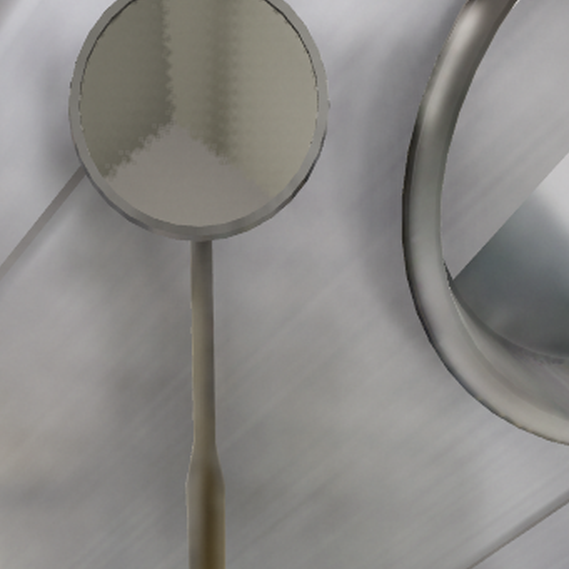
From where the picture was taken, the silver mouth mirror near 179,156 is about five centimetres away.
From where the picture was taken, point 261,191 is about five centimetres away.
From where the picture was taken, point 409,367 is about eleven centimetres away.
From where the picture was taken, point 523,12 is about ten centimetres away.
From where the picture was taken, point 129,304 is about ten centimetres away.
From where the picture was taken, point 536,17 is about ten centimetres away.
